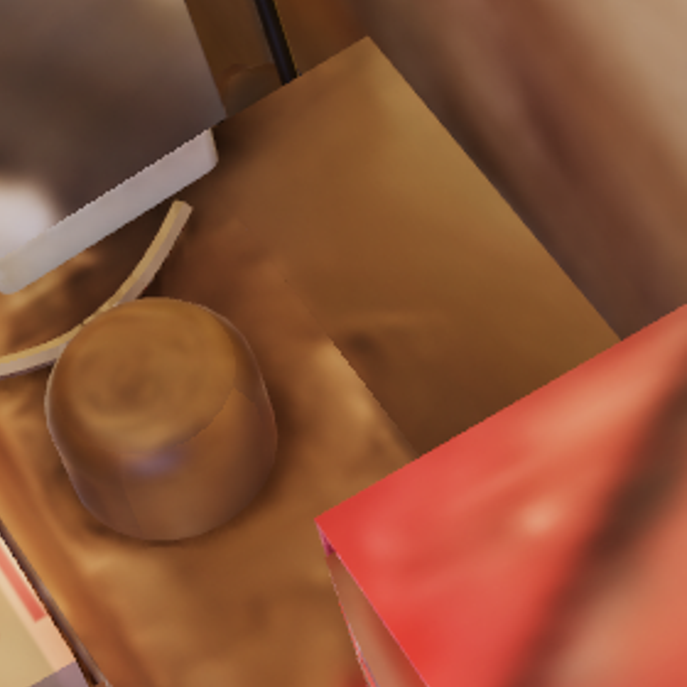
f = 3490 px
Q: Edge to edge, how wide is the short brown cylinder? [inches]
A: 2.9 inches
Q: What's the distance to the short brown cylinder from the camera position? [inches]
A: 45.8 inches
